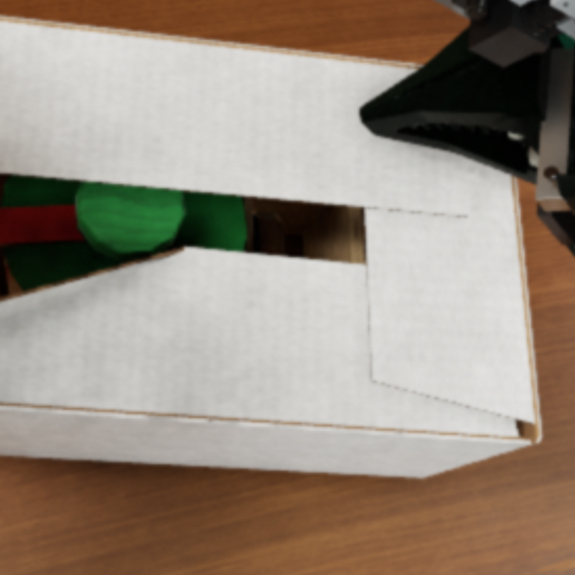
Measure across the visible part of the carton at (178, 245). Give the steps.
Real size ≈ 16.6 cm
Endpoints: (167, 463), (189, 37)
Size in pixels = √((189 - 167)² + (463 - 37)²) = 427 px
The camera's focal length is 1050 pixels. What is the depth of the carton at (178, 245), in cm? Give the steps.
Distance = focal length · real size / size in pixels = 1050 · 16.6 / 427 = 40.8 cm
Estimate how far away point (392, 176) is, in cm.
39.4
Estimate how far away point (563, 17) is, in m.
0.266
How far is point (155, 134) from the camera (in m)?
0.383
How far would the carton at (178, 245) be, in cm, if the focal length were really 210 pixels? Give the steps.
Distance = focal length · real size / size in pixels = 210 · 16.6 / 427 = 8.2 cm
